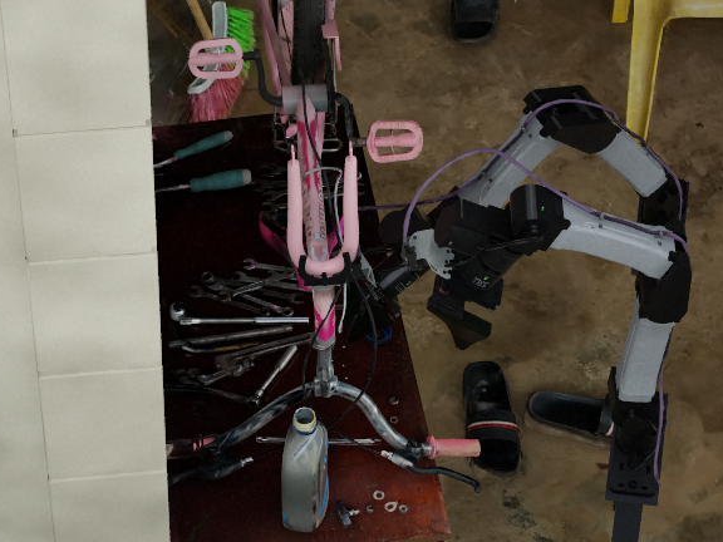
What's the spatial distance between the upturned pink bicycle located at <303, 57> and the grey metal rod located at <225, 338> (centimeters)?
About 47 cm apart.
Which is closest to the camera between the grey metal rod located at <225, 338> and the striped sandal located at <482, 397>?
Looks like the grey metal rod.
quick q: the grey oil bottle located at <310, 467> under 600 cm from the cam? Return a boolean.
true
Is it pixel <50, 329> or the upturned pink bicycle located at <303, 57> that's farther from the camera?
The upturned pink bicycle located at <303, 57> is the farther one.
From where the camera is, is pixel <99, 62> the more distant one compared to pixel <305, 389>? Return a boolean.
false
